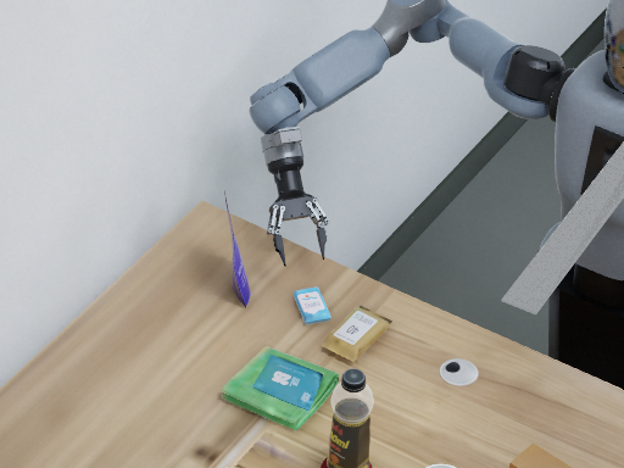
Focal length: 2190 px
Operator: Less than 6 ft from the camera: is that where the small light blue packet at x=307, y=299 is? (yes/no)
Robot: No
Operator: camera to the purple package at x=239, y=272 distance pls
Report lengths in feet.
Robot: ~13 ft
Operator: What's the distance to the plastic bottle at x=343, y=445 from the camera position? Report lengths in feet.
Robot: ~12 ft
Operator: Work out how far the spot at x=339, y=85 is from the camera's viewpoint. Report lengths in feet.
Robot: ~14 ft
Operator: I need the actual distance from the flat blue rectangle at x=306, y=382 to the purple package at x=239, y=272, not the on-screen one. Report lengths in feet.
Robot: ~1 ft
